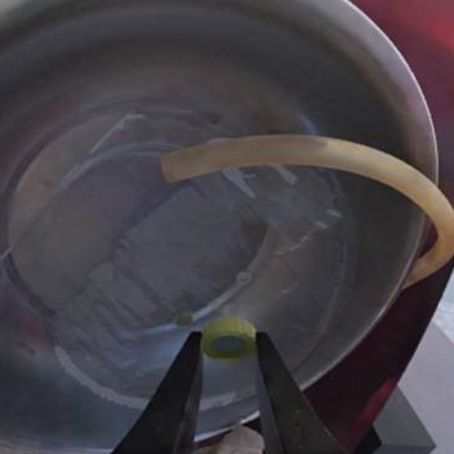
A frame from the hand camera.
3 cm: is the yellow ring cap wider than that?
no
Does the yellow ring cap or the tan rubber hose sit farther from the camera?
The tan rubber hose is further.
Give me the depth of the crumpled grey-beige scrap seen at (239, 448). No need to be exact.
Close to 30 cm.
